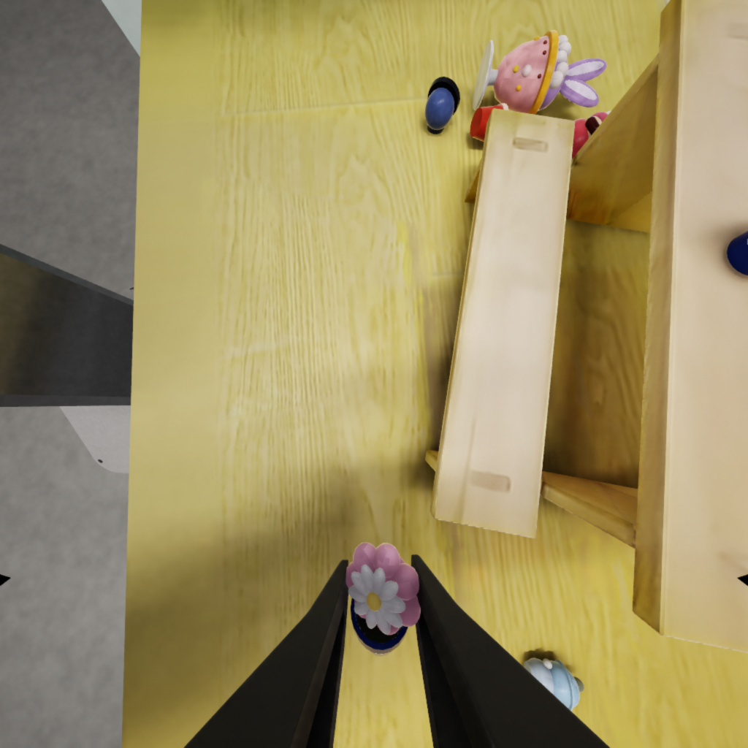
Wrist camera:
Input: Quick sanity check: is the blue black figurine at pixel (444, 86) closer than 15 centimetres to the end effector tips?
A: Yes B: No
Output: B
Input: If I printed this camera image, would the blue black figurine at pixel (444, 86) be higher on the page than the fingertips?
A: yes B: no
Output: A
